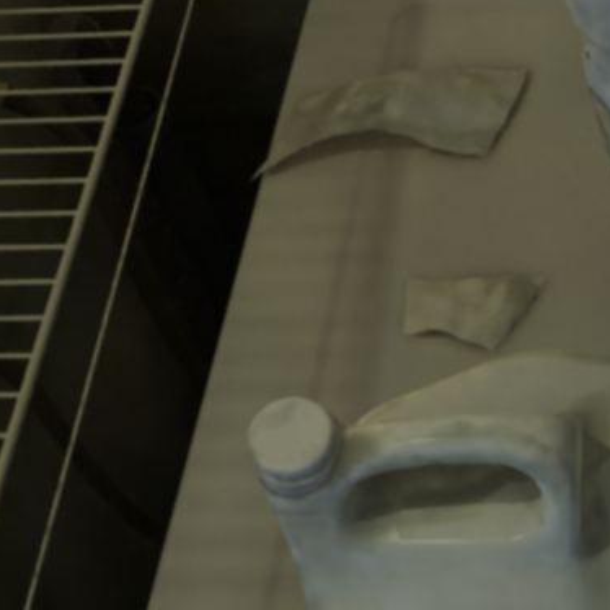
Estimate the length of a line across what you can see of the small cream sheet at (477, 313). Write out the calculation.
Physical size ≈ 7.7 cm
Edges: (404, 313), (521, 313)
Apparent size = 521 - 404 = 117 px
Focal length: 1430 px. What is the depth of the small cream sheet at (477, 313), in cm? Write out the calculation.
Distance = focal length * physical size / apparent size = 1430 * 7.7 / 117 = 94.1 cm
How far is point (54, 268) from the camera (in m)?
1.29
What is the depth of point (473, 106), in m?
1.00
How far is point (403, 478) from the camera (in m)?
0.61
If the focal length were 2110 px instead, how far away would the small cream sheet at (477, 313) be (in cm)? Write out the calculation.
Distance = focal length * physical size / apparent size = 2110 * 7.7 / 117 = 138.9 cm
